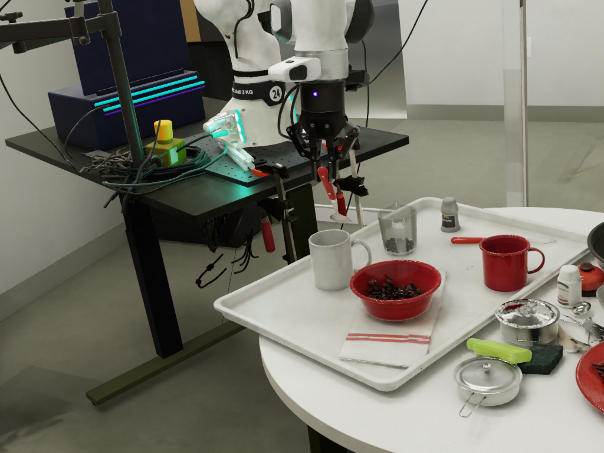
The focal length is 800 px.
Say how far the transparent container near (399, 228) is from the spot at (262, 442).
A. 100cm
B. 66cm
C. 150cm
A
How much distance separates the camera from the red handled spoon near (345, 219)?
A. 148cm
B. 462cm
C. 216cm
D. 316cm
A
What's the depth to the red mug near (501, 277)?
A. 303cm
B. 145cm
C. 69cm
B
